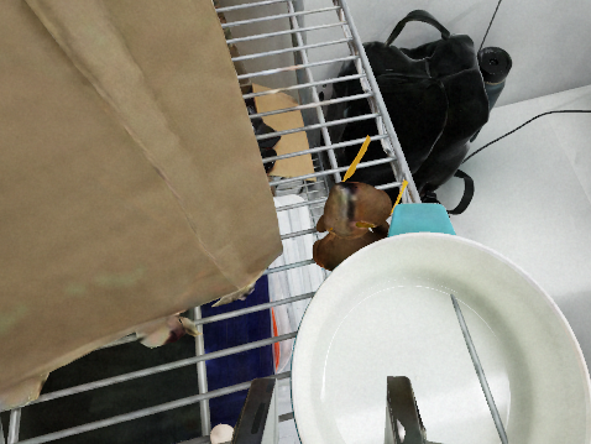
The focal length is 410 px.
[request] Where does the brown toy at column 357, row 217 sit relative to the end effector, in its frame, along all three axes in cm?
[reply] I'd say 1.3 centimeters to the right, 3.7 centimeters up and 11.0 centimeters forward.
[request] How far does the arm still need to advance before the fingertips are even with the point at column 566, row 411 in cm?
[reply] 4.5 centimeters.
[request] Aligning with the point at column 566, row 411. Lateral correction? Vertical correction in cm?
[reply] Needs 10.2 centimeters to the right and 3.6 centimeters down to point at the point at column 566, row 411.
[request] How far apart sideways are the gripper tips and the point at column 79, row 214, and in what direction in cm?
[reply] 9.6 centimeters to the left.
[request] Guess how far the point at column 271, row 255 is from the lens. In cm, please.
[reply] The depth is 24.7 centimeters.
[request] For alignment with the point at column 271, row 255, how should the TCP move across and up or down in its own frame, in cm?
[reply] To line the gripper up with the point at column 271, row 255 in its own frame, it should move 3.9 centimeters to the left and 1.2 centimeters up.
